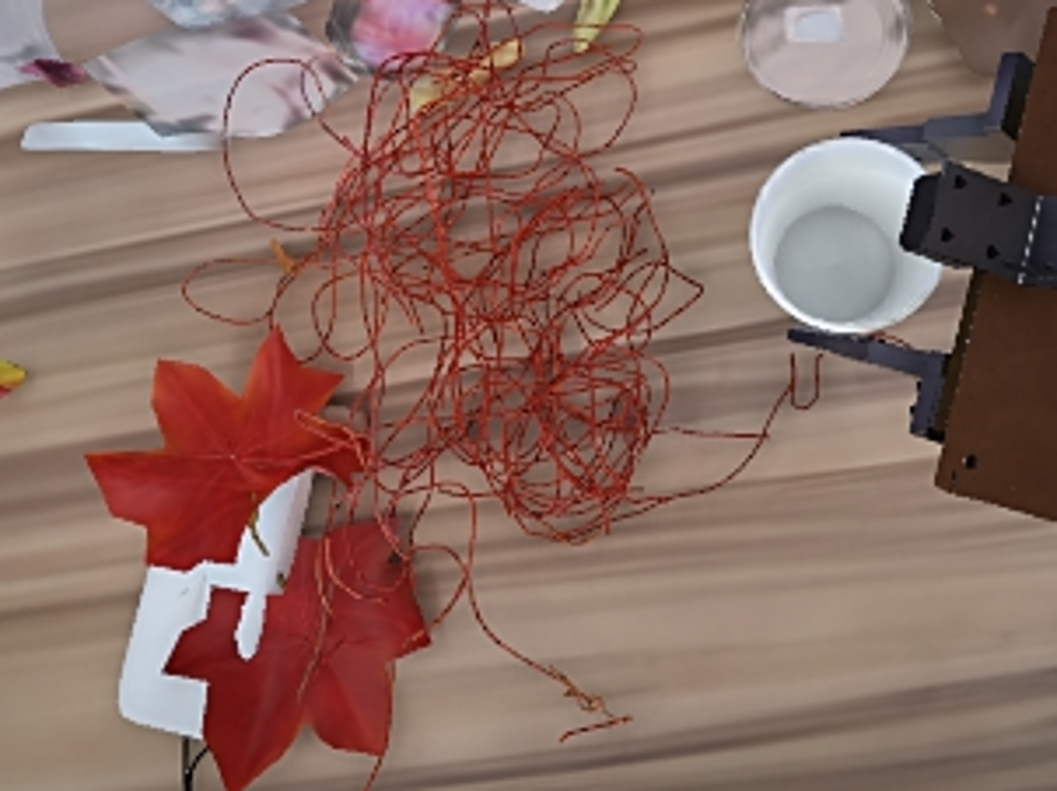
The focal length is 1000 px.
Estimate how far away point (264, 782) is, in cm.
50.3
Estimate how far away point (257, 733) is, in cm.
48.8
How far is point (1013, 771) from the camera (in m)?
0.453
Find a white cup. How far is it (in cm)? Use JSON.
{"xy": [817, 243], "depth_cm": 44.0}
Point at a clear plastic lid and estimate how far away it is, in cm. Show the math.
Location: (855, 5)
Endpoints: (739, 28), (913, 28)
Span in pixels = 913 − 739 = 174 px
True span ≈ 9.3 cm
Distance = focal length × true span / span in pixels = 1000 × 9.3 / 174 = 53.4 cm
